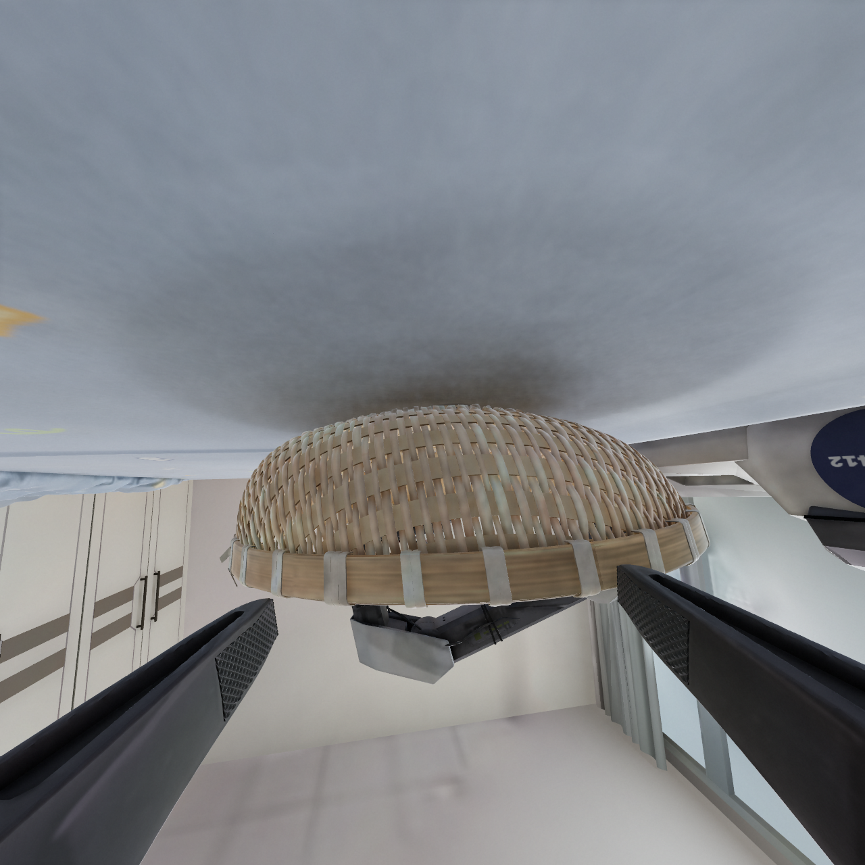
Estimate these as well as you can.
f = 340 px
**Question:** What is the separation between the fingertips and the woven basket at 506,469? Reply in plain English.
**Answer:** 4.8 centimeters away.

**Question:** How far must I translate sideways so my jaws align with the surface at 76,397? Reply in plain English.
**Answer:** 17.3 centimeters to the left.

**Question:** need to line the fingers up with the surface at 158,366, which way, left or right? Reply in plain English.
**Answer:** I'm going with left.

**Question:** What translation, sideways and vertical only, points the jaws at the surface at 299,386? Reply in plain English.
**Answer:** Go 6.6 centimeters to the left and 6.2 centimeters up.

